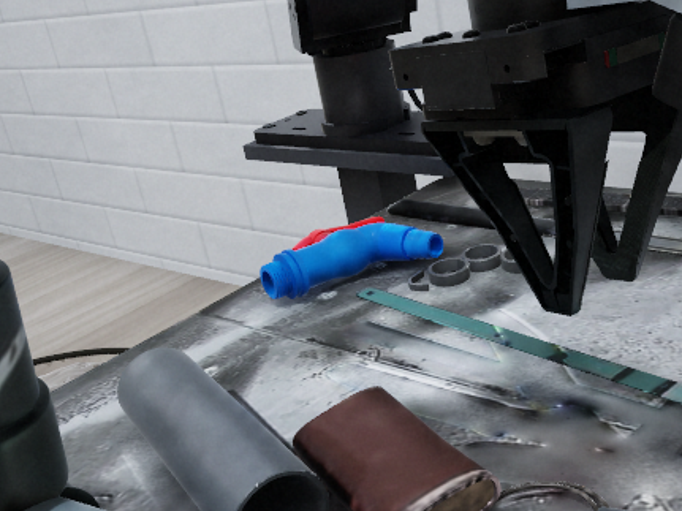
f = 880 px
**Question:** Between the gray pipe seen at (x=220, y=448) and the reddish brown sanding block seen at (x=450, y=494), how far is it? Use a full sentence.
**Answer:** In the real scene, the reddish brown sanding block seen at (x=450, y=494) and the gray pipe seen at (x=220, y=448) are separated by 7.6 cm, point to point.

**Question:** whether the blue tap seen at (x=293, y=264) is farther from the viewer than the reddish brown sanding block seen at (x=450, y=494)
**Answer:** yes

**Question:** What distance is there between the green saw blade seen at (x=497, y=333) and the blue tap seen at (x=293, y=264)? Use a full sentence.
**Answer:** Between the green saw blade seen at (x=497, y=333) and the blue tap seen at (x=293, y=264), the distance is 12.2 cm.

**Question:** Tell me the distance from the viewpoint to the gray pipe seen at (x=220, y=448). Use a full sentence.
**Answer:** The distance from the camera to the gray pipe seen at (x=220, y=448) is 29.1 cm.

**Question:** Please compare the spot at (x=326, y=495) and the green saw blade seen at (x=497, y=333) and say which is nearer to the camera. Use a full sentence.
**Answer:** Between the green saw blade seen at (x=497, y=333) and the spot at (x=326, y=495), the nearer to the camera turns out to be the spot at (x=326, y=495).

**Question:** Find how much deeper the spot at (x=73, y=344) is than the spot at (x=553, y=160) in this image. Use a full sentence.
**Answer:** With the spot at (x=553, y=160) set to zero depth, the spot at (x=73, y=344) sits at 86.5 cm.

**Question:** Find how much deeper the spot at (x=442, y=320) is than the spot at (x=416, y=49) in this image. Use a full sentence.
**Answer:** The additional distance from the camera to the spot at (x=442, y=320), beyond the spot at (x=416, y=49), is 13.2 cm.

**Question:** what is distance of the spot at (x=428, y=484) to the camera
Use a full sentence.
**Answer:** The range from the camera to the spot at (x=428, y=484) is 27.5 cm.

